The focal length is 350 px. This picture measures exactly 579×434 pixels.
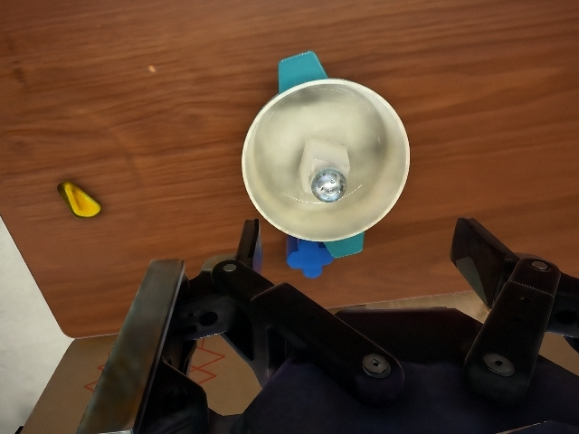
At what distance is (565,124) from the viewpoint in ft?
1.02

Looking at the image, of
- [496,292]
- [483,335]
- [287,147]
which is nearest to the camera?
[483,335]

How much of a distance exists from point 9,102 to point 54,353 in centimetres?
150.1

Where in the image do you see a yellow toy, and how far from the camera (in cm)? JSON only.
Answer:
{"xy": [74, 203], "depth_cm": 33.0}

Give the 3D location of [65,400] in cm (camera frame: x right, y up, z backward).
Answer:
(-24.7, -20.2, -39.0)

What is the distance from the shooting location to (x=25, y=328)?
54.67 inches

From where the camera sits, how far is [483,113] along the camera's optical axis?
1.010ft

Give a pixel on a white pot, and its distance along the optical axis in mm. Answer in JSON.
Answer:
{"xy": [367, 125], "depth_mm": 308}

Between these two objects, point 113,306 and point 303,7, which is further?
point 113,306

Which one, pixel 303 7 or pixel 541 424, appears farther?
pixel 303 7

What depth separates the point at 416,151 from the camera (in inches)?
12.66

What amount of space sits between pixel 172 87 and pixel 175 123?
3.0 centimetres

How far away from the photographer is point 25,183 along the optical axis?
0.33 m

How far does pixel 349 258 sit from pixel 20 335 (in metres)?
1.59

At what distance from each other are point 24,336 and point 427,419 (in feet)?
5.82

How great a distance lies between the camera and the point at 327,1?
0.27 metres

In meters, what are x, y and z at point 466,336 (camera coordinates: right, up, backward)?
(0.044, -0.030, -0.089)

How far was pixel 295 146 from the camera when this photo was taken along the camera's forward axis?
1.034ft

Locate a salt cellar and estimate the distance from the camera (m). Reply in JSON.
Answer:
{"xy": [325, 157], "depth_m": 0.268}

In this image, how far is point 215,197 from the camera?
339 millimetres
